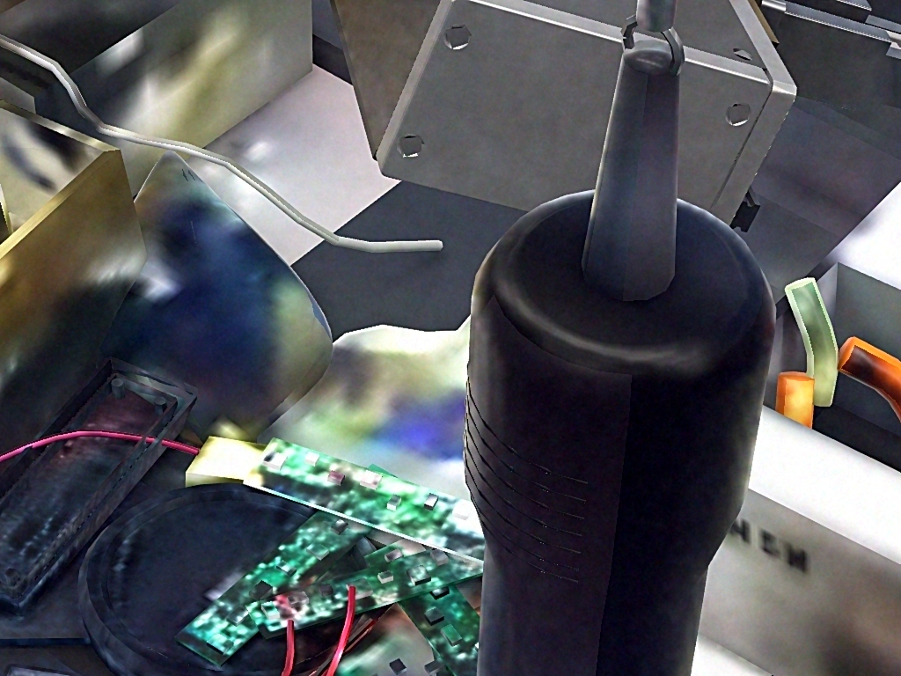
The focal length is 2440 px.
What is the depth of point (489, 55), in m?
0.479
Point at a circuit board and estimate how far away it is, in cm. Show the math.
Pixel: (325, 600)
Edge pixels: (255, 623), (466, 558)
Size in the image = √((466 − 255)² + (623 − 558)²) = 221 px
Actual size ≈ 7.5 cm
Depth = focal length × actual size / size in the image = 2440 × 7.5 / 221 = 82.8 cm
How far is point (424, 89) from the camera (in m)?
0.481
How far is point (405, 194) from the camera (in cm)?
97.0
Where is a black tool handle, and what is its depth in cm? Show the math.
Pixel: (652, 437)
Edge pixels: (469, 332), (772, 347)
Size in the image = √((772 − 469)² + (347 − 332)²) = 303 px
Actual size ≈ 5.1 cm
Depth = focal length × actual size / size in the image = 2440 × 5.1 / 303 = 41.1 cm
